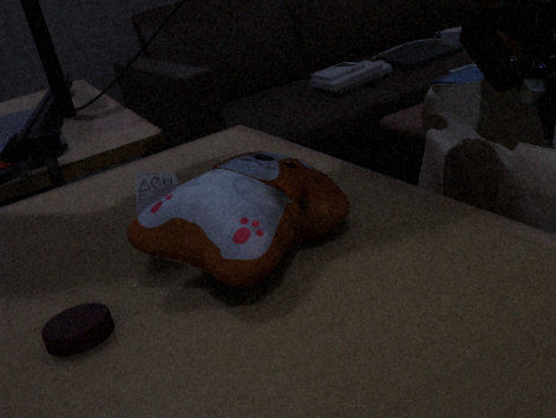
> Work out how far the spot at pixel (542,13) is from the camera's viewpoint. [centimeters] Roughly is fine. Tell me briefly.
Around 48 centimeters.
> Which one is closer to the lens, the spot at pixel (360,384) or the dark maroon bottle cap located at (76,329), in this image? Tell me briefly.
The spot at pixel (360,384) is nearer.
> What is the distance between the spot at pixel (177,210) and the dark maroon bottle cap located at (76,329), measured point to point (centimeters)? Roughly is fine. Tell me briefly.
Roughly 9 centimeters.
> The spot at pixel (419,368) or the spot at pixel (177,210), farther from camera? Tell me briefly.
The spot at pixel (177,210), I'd say.
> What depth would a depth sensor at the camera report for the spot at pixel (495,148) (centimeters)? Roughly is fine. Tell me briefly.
About 46 centimeters.
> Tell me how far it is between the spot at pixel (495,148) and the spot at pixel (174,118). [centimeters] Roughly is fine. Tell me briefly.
Just about 169 centimeters.
